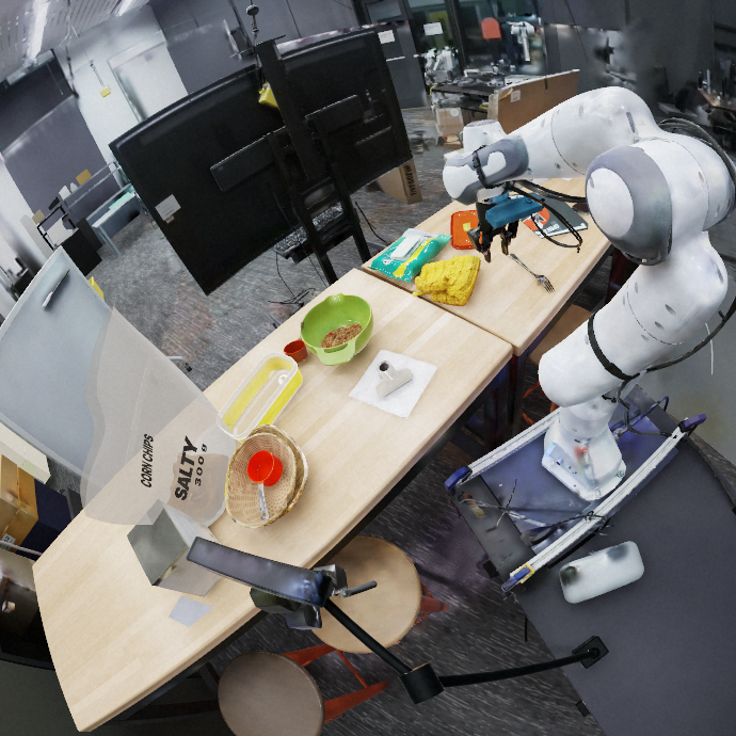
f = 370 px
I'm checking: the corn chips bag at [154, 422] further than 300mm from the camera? Yep
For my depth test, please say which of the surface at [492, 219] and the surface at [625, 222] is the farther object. That's the surface at [492, 219].
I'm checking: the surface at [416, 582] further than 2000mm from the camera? Nope
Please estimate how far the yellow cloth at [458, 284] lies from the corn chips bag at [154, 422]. 775mm
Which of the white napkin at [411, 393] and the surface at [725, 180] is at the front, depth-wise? Closer: the surface at [725, 180]
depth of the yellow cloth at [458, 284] Roughly 907mm from the viewpoint.
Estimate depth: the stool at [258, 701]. It's roughly 688mm from the lens.
